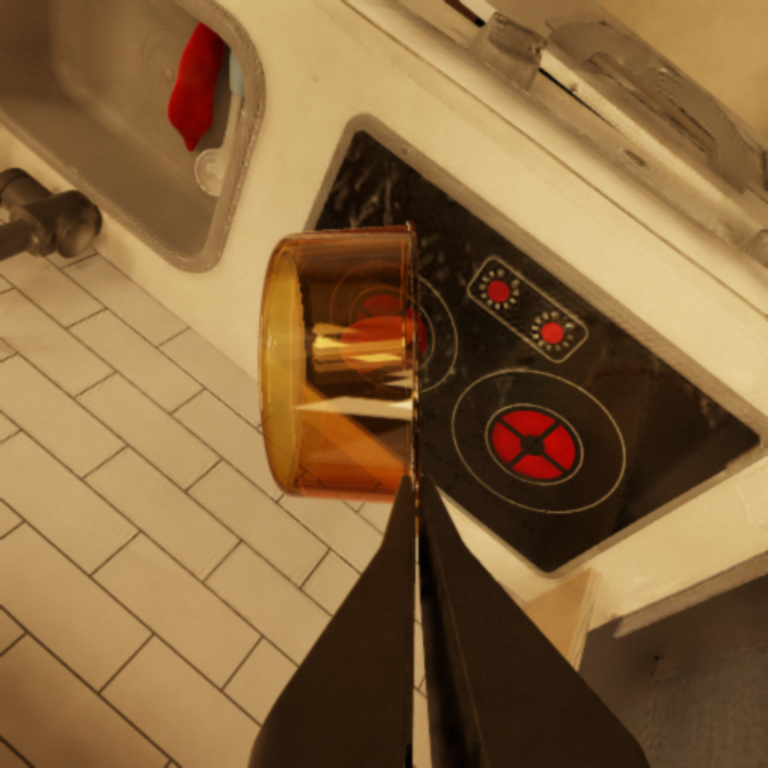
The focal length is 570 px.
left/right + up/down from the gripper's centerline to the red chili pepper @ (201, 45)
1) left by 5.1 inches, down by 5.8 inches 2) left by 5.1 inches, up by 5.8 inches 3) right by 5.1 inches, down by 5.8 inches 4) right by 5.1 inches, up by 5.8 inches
2
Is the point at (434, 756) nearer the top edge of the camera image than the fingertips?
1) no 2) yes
1
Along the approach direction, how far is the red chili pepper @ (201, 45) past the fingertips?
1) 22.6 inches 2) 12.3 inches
2
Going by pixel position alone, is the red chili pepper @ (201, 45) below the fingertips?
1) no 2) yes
1
